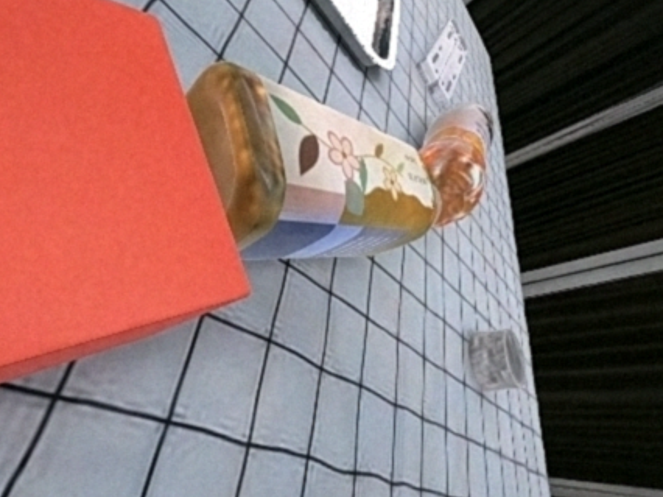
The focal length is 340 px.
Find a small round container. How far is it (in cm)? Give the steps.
Location: (486, 352)
Edge pixels: (480, 330), (493, 390)
Apparent span = sqrt((493 - 480)^2 + (390 - 330)^2) = 61 px
True span ≈ 6.0 cm
Depth = focal length * true span / apparent span = 340 * 6.0 / 61 = 33.4 cm
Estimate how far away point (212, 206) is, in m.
0.081
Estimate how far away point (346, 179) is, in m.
0.136
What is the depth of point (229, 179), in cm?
11.7
